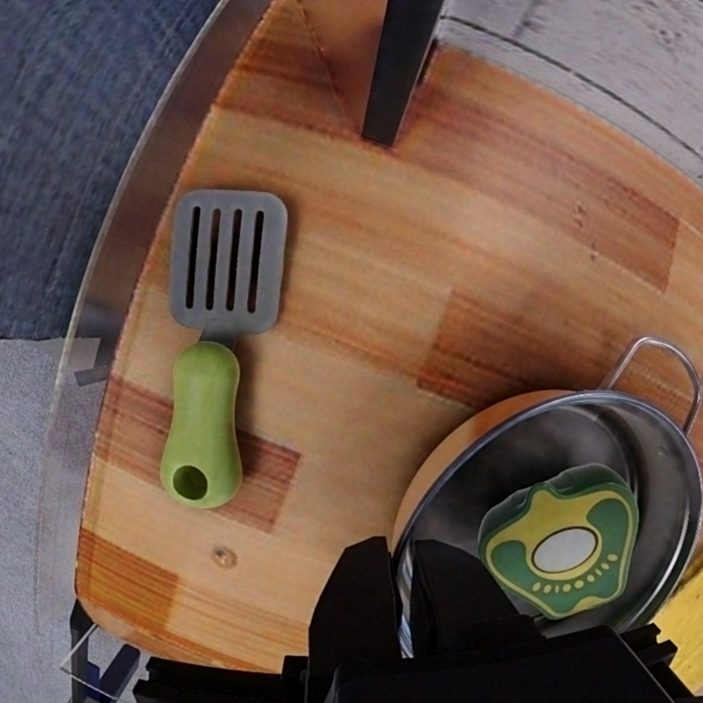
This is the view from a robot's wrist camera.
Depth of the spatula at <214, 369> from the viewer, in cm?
Close to 10.4 cm.
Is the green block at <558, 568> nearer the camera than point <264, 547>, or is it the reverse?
I'd say the green block at <558, 568>.
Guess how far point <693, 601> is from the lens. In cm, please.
It's roughly 12.2 cm from the lens.
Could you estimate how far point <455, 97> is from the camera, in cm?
Roughly 11.5 cm.
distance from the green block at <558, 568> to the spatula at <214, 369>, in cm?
They're about 11.4 cm apart.
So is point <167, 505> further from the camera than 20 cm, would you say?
no
